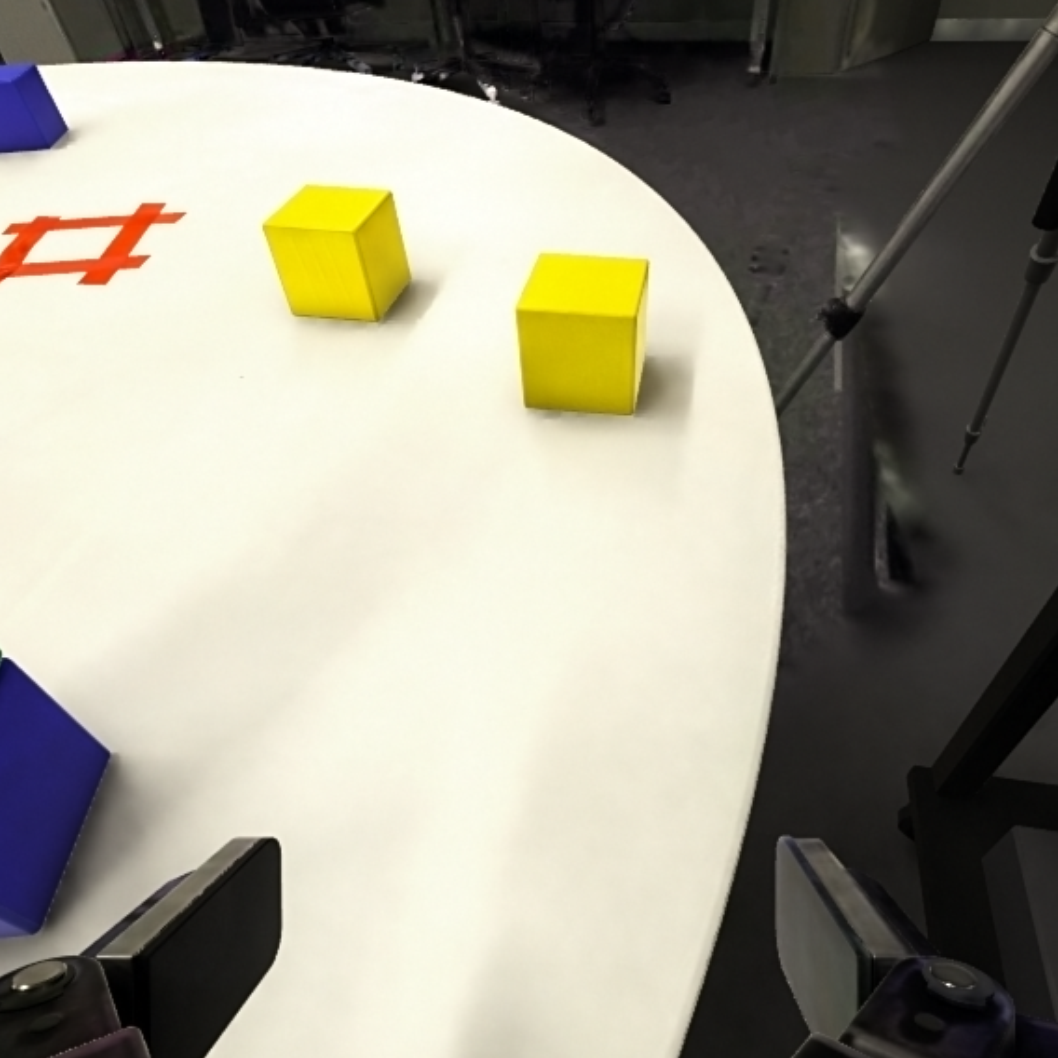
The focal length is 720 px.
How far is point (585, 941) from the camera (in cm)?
17.5
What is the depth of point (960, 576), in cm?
119.2
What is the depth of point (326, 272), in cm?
36.1
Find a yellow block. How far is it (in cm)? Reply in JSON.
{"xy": [360, 265], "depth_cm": 35.4}
